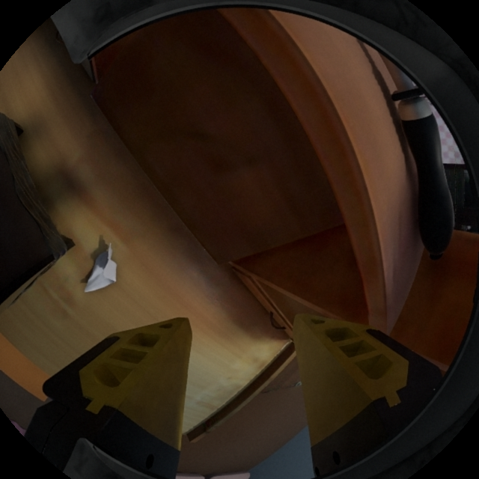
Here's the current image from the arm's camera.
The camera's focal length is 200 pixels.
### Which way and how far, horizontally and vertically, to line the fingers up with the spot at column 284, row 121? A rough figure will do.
Right 4 cm and up 11 cm.

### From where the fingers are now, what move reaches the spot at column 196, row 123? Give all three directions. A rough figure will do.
Left 5 cm, up 12 cm and forward 16 cm.

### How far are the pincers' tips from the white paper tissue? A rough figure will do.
20 cm.

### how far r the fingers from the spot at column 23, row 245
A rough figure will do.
19 cm.

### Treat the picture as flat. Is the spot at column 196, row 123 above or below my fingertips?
Above.

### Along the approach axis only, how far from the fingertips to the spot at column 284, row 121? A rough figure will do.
13 cm.

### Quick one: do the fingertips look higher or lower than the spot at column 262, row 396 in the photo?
Higher.

